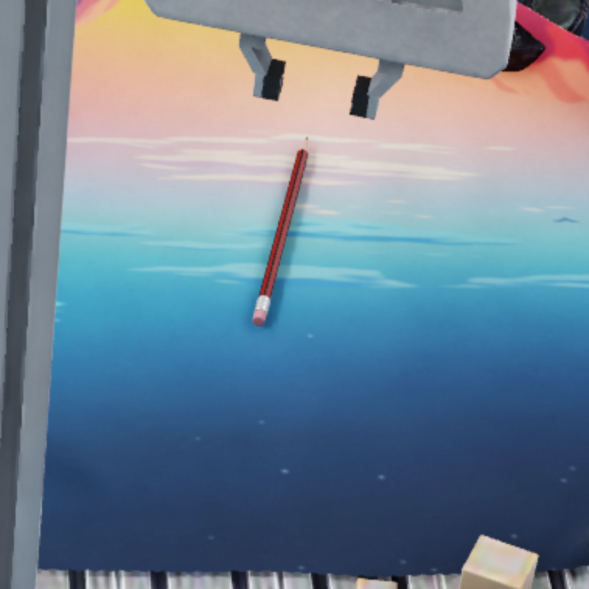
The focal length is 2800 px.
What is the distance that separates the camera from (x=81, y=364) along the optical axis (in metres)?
1.488

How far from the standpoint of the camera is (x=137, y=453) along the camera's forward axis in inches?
56.51

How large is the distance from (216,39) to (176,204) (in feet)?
0.603

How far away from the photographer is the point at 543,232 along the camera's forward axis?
163.3cm

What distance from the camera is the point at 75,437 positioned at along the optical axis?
1439 mm

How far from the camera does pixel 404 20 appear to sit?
150.1 cm

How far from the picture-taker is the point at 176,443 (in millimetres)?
1445

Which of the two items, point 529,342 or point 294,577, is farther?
point 529,342

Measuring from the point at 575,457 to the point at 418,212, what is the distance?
22.3 cm

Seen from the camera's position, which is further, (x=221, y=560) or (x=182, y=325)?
(x=182, y=325)

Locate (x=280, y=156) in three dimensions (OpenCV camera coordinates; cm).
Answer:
(-0.8, -8.2, 166.3)

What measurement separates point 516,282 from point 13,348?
54.1cm

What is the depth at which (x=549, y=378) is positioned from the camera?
1524mm

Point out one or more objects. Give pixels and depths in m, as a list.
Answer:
- wooden block (499, 574): 1.354 m
- pencil (269, 277): 1.555 m

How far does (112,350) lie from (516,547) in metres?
0.261

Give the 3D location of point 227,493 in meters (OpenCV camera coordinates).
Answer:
(-0.034, 0.101, 1.418)

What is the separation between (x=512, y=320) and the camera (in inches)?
61.48

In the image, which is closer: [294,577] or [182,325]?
[294,577]
